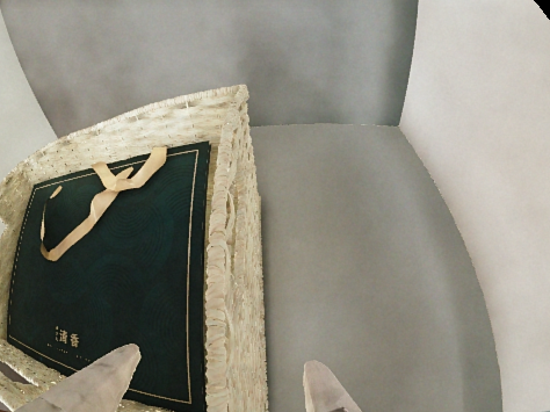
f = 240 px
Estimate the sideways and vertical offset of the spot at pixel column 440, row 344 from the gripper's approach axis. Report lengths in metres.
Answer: 0.181 right, then 0.070 down
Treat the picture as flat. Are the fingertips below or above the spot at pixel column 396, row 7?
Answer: below
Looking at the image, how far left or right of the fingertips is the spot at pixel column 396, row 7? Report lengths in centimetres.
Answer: 21.1 right
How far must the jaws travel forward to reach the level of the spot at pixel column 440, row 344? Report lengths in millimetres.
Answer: 81
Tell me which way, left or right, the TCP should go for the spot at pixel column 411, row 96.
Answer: right
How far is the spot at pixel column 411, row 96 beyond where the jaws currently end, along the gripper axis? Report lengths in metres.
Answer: 0.273
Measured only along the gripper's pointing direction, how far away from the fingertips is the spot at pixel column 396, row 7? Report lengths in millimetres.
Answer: 189
